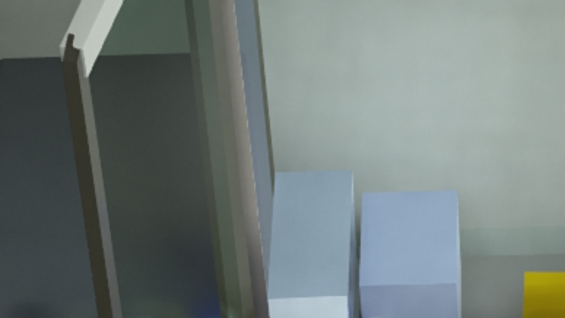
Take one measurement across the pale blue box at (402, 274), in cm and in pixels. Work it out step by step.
Actual span ≈ 10.8 cm
Edges: (359, 274), (460, 274)
Span in pixels = 460 - 359 = 101 px
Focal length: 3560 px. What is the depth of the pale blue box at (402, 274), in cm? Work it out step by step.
Distance = focal length * actual span / span in pixels = 3560 * 10.8 / 101 = 380.7 cm
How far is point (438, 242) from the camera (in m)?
3.66
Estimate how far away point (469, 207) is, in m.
3.82
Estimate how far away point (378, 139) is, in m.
3.76
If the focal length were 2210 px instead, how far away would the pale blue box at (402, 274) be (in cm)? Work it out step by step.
Distance = focal length * actual span / span in pixels = 2210 * 10.8 / 101 = 236.3 cm
